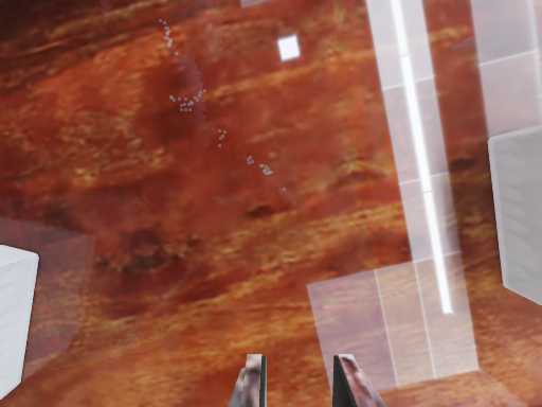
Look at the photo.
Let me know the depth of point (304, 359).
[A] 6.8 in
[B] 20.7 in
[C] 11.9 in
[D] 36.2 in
[A] 6.8 in
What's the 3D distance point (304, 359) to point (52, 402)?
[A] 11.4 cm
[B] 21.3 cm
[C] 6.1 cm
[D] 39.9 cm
[B] 21.3 cm
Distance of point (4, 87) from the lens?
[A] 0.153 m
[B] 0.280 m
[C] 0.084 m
[A] 0.153 m
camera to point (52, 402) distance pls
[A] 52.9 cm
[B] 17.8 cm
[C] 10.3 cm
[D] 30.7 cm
[B] 17.8 cm
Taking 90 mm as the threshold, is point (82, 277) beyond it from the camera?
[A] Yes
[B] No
[A] Yes
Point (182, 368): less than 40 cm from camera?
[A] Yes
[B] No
[A] Yes
